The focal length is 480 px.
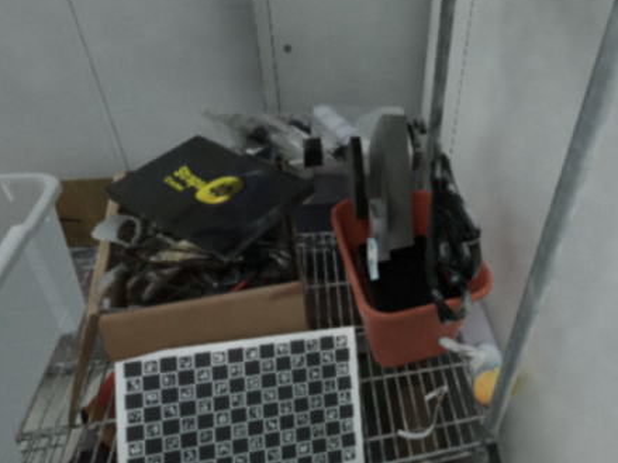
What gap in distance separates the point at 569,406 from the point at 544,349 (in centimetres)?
9.5

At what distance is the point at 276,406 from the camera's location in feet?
2.356

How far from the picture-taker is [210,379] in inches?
28.57

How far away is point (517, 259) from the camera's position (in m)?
0.736

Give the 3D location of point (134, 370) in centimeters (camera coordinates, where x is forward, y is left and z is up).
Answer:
(73.1, 19.6, -17.9)

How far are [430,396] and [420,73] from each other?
1030mm

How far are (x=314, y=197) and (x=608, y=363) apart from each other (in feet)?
2.919

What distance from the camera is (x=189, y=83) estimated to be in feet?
5.057

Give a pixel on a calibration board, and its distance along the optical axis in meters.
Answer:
(307, 397), 0.717 meters

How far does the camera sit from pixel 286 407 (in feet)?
2.354

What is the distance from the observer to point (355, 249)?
919 mm

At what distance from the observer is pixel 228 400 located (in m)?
0.722

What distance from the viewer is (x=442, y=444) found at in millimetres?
1240

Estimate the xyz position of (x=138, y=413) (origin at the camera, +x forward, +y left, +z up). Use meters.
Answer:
(0.725, 0.190, -0.232)
